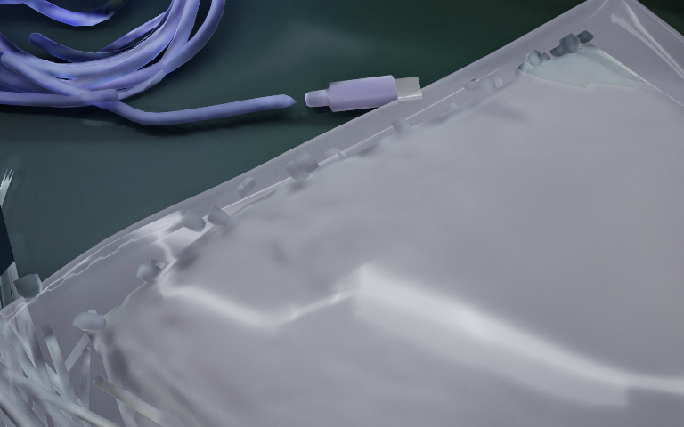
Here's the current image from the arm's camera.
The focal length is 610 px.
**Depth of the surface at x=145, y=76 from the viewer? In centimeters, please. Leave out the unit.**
18.2

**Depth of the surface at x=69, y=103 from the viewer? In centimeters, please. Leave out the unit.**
17.6

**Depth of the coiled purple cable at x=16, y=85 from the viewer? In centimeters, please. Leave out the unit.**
17.9

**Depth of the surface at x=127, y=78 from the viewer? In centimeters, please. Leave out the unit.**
18.1

